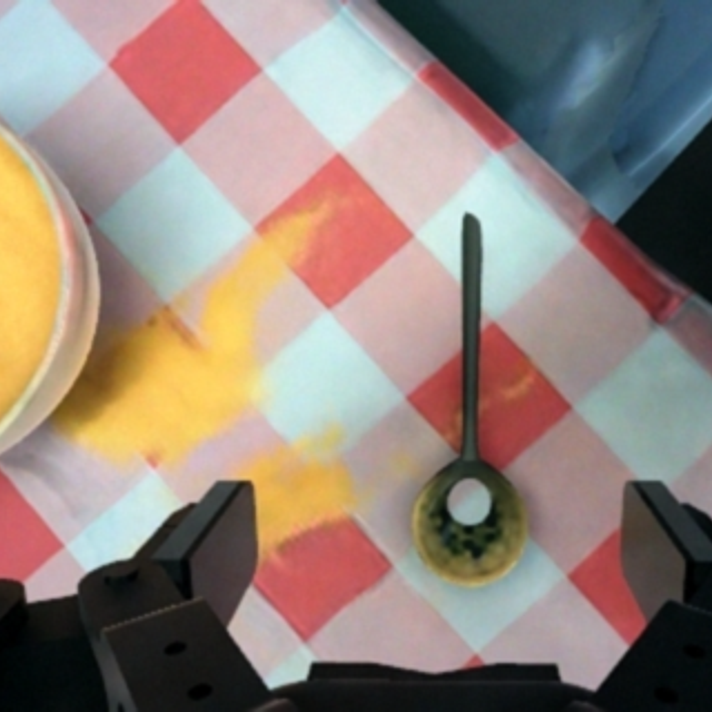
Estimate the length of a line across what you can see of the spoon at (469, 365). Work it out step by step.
True size ~ 12.5 cm
Edges: (469, 213), (469, 586)
Size in the image = 586 - 213 = 373 px
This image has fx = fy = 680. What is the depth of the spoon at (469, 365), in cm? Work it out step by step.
Distance from the camera = focal length * true size / size in the image = 680 * 12.5 / 373 = 22.8 cm
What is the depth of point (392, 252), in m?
0.238
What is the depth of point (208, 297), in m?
0.239
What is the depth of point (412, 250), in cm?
23.8
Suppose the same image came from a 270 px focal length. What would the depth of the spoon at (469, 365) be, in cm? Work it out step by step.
Distance from the camera = focal length * true size / size in the image = 270 * 12.5 / 373 = 9.0 cm
